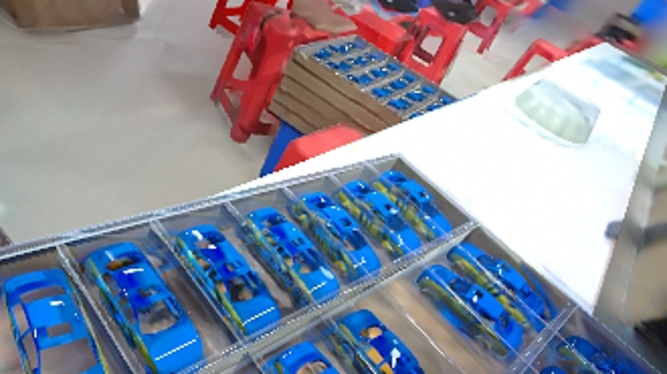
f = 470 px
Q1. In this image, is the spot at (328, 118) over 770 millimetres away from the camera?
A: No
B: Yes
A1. B

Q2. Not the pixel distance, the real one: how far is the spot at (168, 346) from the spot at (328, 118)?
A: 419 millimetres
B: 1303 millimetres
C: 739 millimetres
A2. B

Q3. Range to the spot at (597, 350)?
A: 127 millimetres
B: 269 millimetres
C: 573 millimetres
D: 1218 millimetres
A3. C

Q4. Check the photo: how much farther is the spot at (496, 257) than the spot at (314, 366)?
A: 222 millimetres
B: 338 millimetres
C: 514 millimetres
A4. A

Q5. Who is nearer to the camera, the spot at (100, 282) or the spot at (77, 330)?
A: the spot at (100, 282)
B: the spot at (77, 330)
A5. B

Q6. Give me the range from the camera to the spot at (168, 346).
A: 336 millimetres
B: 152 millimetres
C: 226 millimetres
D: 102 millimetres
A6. A

